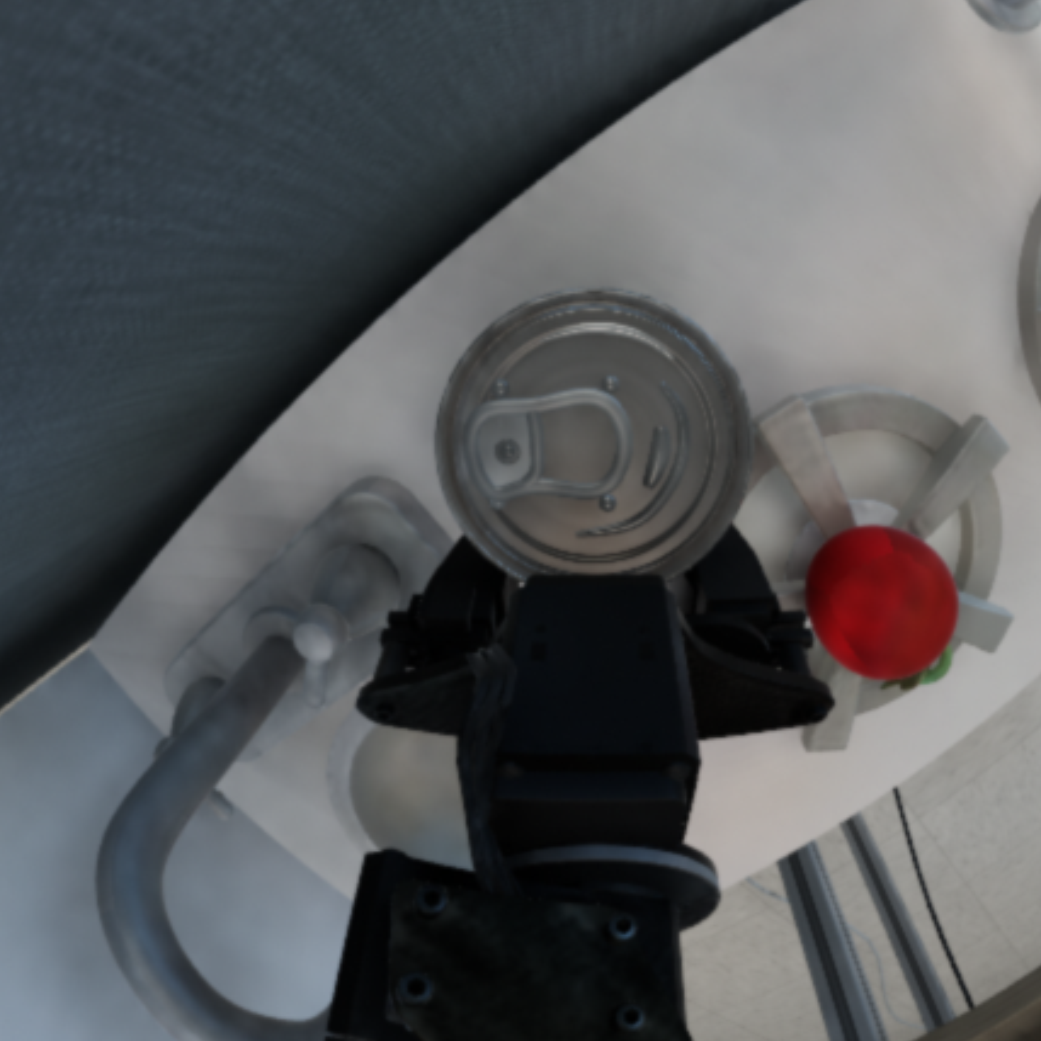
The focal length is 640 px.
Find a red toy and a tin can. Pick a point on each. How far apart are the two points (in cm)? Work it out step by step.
Red toy: at (886, 627), depth ≈ 16.5 cm
Tin can: at (583, 423), depth ≈ 13.7 cm
Difference in the image plane ≈ 10.2 cm
Depth difference = 16.5 - 13.7 = 2.8 cm
Distance = sqrt(difference in the image plane^2 + depth difference^2) = sqrt(10.2^2 + 2.8^2) = 10.6 cm
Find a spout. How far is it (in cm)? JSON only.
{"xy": [202, 1008], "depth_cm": 8.6}
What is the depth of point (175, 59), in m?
0.059
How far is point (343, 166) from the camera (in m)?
0.125
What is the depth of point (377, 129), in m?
0.120
